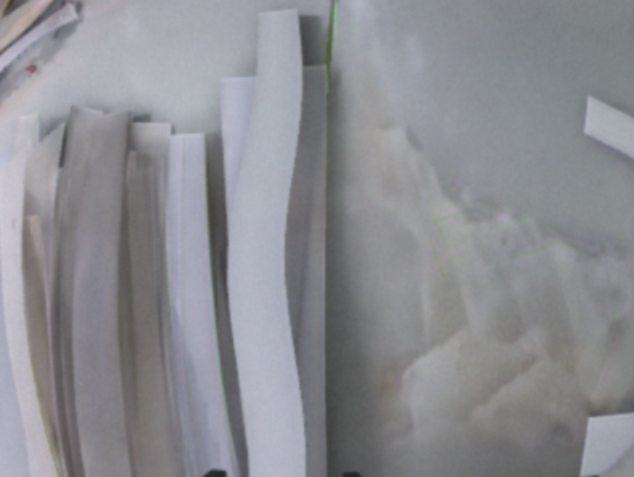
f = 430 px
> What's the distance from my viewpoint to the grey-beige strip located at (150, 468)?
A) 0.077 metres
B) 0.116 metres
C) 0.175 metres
B) 0.116 metres
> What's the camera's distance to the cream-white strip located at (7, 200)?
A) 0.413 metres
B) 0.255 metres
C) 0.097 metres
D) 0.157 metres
D) 0.157 metres
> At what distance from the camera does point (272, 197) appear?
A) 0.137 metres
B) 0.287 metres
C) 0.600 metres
A) 0.137 metres
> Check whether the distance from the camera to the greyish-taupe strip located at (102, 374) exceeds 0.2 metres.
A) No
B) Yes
A) No
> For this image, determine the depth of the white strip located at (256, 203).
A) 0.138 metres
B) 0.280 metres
A) 0.138 metres
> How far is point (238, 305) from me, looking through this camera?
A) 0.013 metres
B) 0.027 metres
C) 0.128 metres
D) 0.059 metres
C) 0.128 metres
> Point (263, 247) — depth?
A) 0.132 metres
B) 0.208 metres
A) 0.132 metres
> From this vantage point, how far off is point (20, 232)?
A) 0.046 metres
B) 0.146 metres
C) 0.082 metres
B) 0.146 metres
